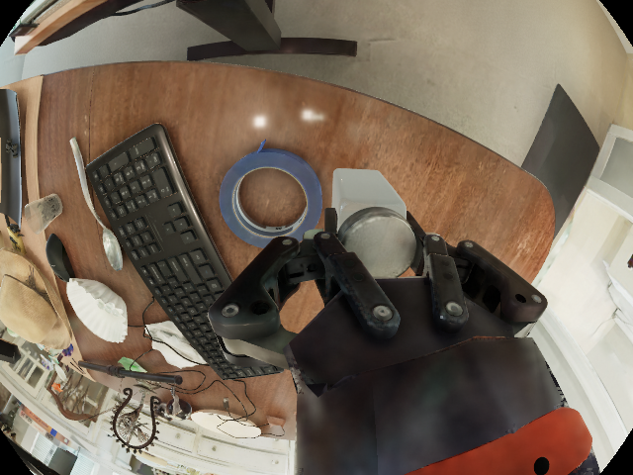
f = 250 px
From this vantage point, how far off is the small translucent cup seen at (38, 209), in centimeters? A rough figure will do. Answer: about 22 cm
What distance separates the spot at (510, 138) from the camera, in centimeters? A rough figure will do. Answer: about 91 cm
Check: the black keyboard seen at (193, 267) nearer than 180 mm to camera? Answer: nope
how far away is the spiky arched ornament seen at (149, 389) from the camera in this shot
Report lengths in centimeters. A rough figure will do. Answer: about 49 cm
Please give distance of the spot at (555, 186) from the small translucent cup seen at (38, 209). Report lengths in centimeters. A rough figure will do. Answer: about 200 cm
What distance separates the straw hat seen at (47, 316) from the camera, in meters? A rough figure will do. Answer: about 0.35 m
